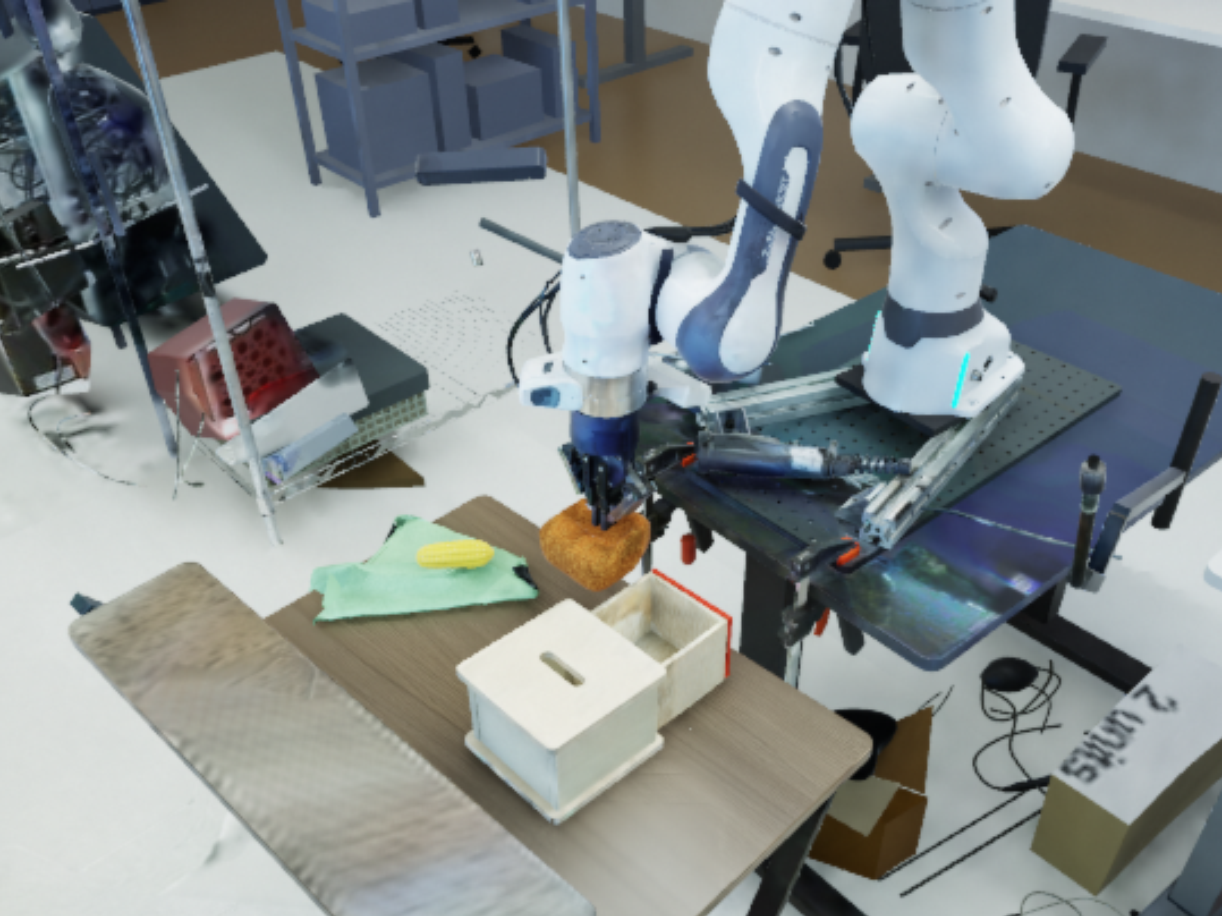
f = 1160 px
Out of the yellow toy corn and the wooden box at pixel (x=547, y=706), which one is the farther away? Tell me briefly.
the yellow toy corn
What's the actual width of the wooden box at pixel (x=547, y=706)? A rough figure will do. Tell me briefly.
Around 0.2 m across.
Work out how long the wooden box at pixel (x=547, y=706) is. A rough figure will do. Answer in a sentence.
It's 0.3 m long.
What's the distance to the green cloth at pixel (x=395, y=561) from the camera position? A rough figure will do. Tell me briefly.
Depth: 1.4 m.
